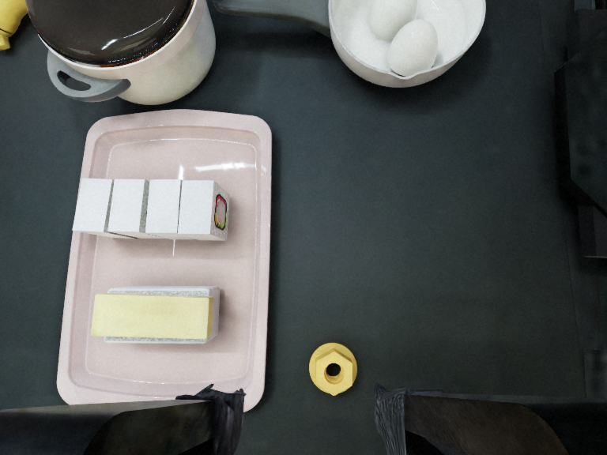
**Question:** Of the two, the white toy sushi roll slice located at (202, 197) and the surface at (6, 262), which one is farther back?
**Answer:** surface at (6, 262)

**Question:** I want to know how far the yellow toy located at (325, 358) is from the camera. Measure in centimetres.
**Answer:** 19.6

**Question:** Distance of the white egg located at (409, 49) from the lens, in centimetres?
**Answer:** 21.3

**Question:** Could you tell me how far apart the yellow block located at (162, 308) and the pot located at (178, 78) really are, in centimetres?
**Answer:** 16.7

